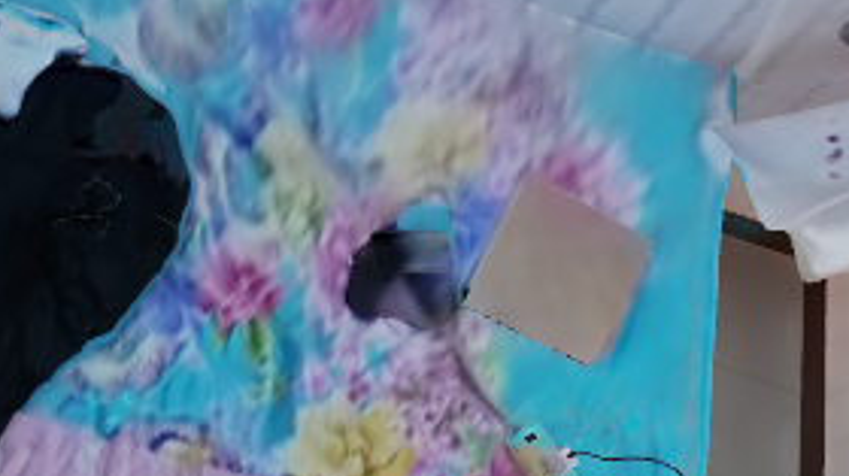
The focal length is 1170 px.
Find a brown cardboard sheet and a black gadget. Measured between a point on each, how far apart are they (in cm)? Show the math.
Brown cardboard sheet: at (574, 301), depth ≈ 199.8 cm
Black gadget: at (386, 274), depth ≈ 194.9 cm
Offset in the image plane ≈ 32.9 cm
Depth offset = 199.8 - 194.9 = 4.9 cm
Total distance = √(offset in the image plane² + depth offset²) = √(32.9² + 4.9²) = 33.3 cm
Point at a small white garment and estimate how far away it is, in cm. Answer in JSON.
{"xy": [31, 40], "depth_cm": 199.6}
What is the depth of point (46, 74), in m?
1.995
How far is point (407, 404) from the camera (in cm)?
185.9
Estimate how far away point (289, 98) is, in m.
2.086
